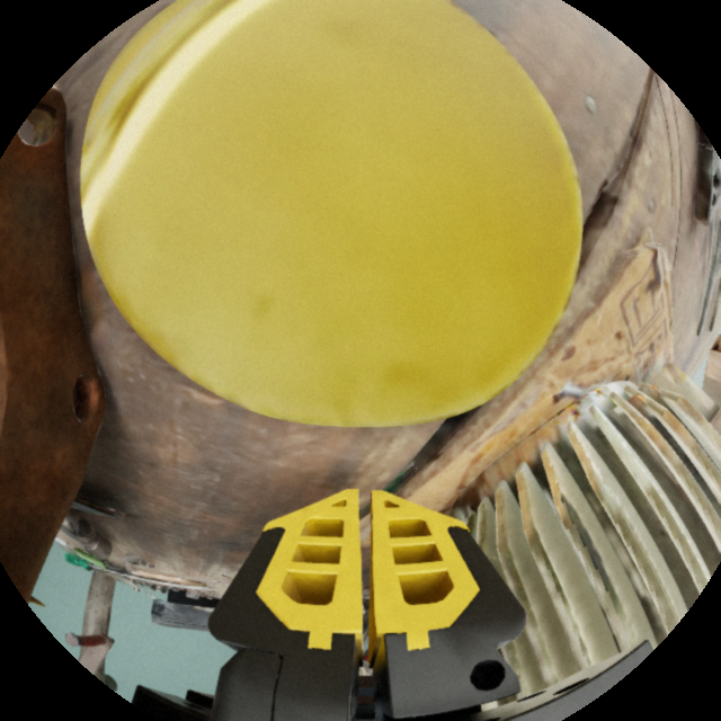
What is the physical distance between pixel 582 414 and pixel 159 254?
0.189 m

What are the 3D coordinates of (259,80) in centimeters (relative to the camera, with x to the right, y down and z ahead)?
(-2.5, -7.0, 4.3)

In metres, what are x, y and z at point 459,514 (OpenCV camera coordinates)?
(0.061, 0.094, 0.150)

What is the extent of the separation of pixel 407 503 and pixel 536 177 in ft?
0.364

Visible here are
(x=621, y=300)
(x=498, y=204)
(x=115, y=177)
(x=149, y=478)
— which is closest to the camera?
(x=115, y=177)

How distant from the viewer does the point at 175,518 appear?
15.6 cm

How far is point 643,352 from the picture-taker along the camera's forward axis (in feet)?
0.387

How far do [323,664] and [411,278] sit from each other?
9.2 centimetres

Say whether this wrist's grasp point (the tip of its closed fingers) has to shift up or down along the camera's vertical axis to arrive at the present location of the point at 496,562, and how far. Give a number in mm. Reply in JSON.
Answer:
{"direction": "down", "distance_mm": 38}

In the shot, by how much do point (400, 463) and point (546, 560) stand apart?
0.085 m

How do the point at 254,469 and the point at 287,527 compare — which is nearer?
the point at 287,527

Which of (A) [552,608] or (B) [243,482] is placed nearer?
(A) [552,608]

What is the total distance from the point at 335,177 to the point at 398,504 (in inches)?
3.74

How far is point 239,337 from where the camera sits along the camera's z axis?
0.085 meters

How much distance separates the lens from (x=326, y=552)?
0.059m

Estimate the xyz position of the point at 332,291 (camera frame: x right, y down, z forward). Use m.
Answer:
(-0.008, -0.020, 0.082)

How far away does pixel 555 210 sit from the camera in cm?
7.0

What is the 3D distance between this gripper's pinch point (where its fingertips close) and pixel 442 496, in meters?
0.082

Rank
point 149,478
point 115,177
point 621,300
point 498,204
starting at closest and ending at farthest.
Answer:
1. point 115,177
2. point 498,204
3. point 621,300
4. point 149,478

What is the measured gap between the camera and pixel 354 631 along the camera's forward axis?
3.2 cm

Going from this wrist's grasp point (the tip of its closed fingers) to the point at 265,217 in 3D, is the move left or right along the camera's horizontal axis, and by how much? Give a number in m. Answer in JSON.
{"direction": "left", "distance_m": 0.027}

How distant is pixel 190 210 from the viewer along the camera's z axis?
59 millimetres

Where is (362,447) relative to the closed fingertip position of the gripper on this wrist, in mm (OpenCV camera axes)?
(-1, -12, 30)

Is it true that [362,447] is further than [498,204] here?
Yes

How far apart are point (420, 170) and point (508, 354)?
70 millimetres

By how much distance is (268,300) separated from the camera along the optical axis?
0.263ft

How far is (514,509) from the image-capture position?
109 millimetres
